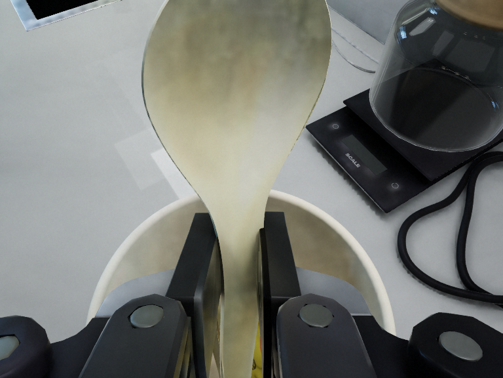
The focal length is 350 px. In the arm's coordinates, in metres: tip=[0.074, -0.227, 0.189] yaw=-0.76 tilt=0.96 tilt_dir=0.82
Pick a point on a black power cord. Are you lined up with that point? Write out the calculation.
Black power cord: at (462, 270)
Going straight down, the gripper lands at: (248, 325)
Gap right in the image: about 0.170 m
Gap up in the image: about 0.059 m
Image right, in the arm's axes = (cos(yaw), sin(yaw)) = (cos(-0.76), sin(-0.76)) = (0.725, -0.689)
Image up, in the arm's axes = (-sin(yaw), cos(yaw)) = (0.689, 0.725)
Move = gap right * image right + gap up * image up = 0.170 * (0.725, -0.689) + 0.059 * (0.689, 0.725) = (0.164, -0.074) m
New position = tip + move = (0.074, -0.227) + (0.164, -0.074) = (0.238, -0.301) m
Length of the move = sqrt(0.164^2 + (-0.074)^2) = 0.180 m
Lined up (within 0.02 m)? 0.180 >= 0.02, so no
